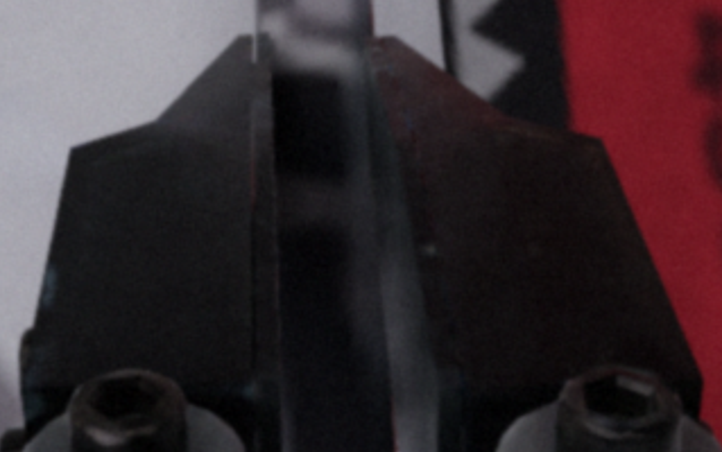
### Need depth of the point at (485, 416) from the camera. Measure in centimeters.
~8.1cm

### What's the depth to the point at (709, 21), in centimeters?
~17.8cm

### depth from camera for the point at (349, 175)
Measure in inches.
~5.2in

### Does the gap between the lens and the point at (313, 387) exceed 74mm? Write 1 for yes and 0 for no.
1

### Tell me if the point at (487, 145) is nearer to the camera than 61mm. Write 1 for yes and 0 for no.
0

